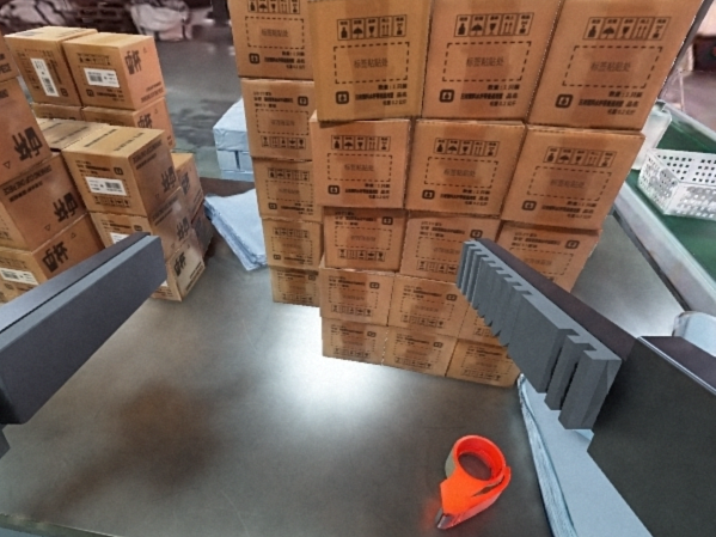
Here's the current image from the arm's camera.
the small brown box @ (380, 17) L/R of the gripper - right
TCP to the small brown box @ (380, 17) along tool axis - 0.405 meters
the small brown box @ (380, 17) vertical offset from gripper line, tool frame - up: 0.126 meters
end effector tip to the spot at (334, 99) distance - 0.435 meters
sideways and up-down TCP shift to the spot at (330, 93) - right: 0.009 meters, up: 0.057 meters
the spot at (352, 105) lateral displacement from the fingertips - right: 0.035 meters
